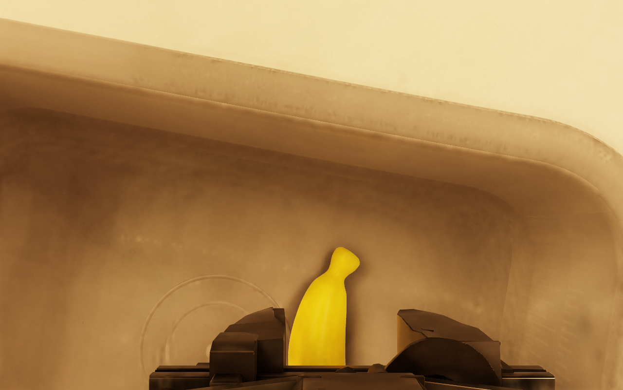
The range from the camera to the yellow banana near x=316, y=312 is 195mm.
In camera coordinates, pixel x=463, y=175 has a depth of 178mm.
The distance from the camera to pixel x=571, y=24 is 147mm.
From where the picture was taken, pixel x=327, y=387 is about 107mm away.
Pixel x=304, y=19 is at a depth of 147mm.
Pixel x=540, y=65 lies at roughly 147mm from the camera.
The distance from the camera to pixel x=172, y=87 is 141mm.
